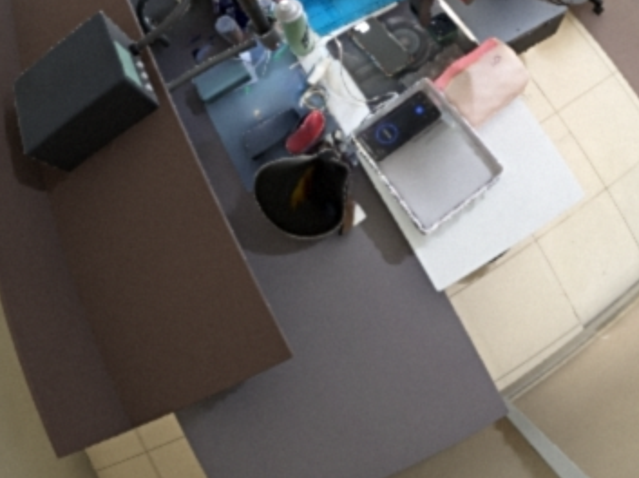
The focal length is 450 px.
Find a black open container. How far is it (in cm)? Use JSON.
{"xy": [295, 209], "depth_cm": 94.5}
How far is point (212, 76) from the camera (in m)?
1.10
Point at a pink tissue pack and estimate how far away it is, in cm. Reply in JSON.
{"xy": [464, 82], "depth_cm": 89.6}
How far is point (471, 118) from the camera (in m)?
0.90
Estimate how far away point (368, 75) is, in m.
1.05
